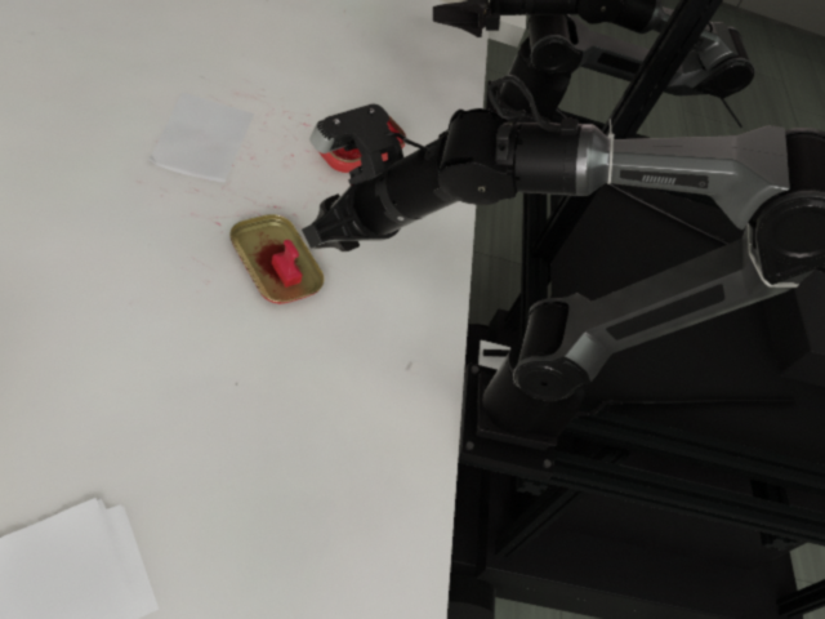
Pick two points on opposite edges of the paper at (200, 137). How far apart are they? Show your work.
True size ~ 10.4 cm
Edge pixels: (167, 123), (236, 153)
Size in pixels = sqrt((236 - 167)**2 + (153 - 123)**2) = 75 px
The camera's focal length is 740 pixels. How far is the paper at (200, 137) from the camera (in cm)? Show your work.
Distance = focal length * true size / size in pixels = 740 * 10.4 / 75 = 102.6 cm
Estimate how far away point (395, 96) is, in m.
1.20
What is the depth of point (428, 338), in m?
0.93
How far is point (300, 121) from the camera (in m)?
1.10
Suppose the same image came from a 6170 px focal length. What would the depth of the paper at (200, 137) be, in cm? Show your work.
Distance = focal length * true size / size in pixels = 6170 * 10.4 / 75 = 855.6 cm
